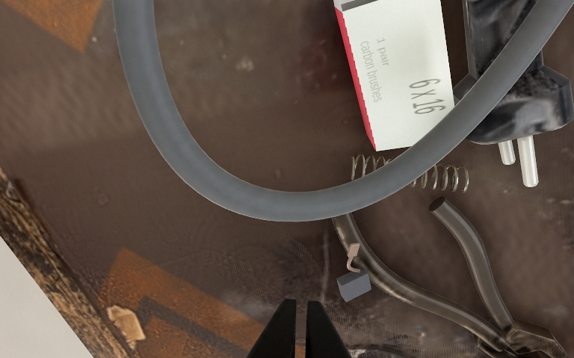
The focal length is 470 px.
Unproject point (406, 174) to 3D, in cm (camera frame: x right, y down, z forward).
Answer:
(3.5, -0.1, 13.5)

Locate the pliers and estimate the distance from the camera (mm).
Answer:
[527,340], 213 mm

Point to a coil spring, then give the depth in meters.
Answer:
(445, 167), 0.178 meters

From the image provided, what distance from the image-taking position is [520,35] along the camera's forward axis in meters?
0.131

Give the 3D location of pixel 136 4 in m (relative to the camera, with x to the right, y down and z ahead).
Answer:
(-0.031, -0.036, 0.096)

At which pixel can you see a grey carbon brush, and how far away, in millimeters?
(350,291), 191 millimeters

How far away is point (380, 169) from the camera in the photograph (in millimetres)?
137

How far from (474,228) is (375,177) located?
0.263ft

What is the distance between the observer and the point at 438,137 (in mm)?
135

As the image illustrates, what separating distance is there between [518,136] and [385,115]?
0.138ft

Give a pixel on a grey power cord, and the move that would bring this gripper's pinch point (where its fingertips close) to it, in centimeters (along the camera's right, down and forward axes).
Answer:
(498,74), offset (5.6, -6.4, 1.9)

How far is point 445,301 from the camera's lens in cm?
20.4

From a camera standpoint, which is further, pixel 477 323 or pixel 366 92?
pixel 477 323

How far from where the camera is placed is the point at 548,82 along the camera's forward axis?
14.3 cm

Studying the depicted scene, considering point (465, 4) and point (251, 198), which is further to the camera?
point (465, 4)

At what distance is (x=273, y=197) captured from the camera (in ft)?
0.407

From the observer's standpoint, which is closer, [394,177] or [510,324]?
[394,177]

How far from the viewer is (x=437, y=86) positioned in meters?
0.153

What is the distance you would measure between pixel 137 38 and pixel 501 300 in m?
0.188

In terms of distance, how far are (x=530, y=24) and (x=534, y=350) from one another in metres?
0.156

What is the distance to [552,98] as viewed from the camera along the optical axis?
143 millimetres
